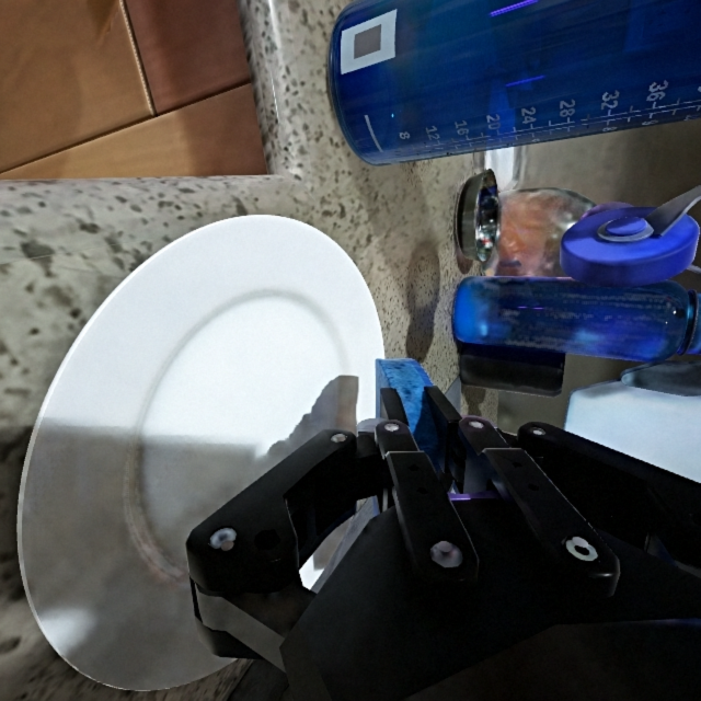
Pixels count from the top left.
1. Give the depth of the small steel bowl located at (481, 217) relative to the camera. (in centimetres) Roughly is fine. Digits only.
51
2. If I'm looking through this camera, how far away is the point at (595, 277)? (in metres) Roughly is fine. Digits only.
0.21
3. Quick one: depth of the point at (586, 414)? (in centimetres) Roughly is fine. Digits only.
44
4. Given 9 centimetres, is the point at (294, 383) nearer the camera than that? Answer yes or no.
No
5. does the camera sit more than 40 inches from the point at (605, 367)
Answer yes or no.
No
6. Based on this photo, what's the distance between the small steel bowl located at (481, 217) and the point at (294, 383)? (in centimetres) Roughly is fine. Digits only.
42
